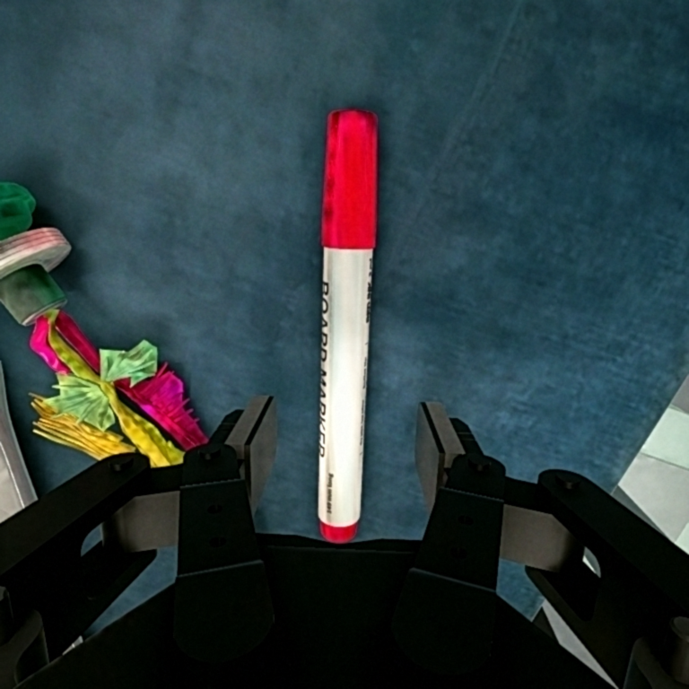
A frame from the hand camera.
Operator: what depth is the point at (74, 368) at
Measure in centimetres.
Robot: about 15.2 centimetres
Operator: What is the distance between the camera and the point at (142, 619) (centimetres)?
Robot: about 6.9 centimetres
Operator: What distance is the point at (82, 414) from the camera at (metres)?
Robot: about 0.157 metres
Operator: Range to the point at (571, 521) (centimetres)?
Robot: about 9.6 centimetres
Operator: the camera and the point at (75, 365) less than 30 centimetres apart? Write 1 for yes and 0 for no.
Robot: 1
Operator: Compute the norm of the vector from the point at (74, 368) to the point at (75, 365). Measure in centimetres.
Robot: about 0.1 centimetres
